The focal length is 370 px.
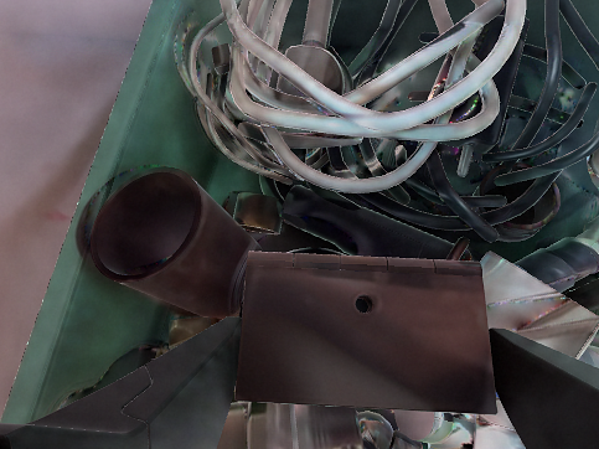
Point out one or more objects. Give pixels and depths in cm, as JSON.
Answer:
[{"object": "brown rectangular plate", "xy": [318, 346], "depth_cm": 10.0}]

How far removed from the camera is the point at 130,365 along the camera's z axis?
189 mm

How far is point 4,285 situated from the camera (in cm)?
20.3

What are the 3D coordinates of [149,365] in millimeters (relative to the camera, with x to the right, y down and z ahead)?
(-28, 27, 71)

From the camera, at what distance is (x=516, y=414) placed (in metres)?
0.089

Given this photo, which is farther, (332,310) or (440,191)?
(440,191)

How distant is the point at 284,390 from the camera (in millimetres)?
97

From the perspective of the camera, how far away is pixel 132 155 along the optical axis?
159 millimetres

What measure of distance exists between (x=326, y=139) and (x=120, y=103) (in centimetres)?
8.8

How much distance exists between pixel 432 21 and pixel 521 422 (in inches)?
8.23

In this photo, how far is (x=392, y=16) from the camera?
0.182 metres

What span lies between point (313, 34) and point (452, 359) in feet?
0.495

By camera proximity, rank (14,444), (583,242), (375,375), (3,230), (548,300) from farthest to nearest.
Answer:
(3,230), (583,242), (548,300), (375,375), (14,444)

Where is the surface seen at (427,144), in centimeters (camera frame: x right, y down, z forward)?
(5.0, -3.1, 14.6)

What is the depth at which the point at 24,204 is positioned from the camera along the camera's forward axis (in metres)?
0.204

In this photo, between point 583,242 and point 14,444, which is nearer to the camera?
point 14,444

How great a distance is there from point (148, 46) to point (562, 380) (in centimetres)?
18.0

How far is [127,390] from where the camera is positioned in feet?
0.201
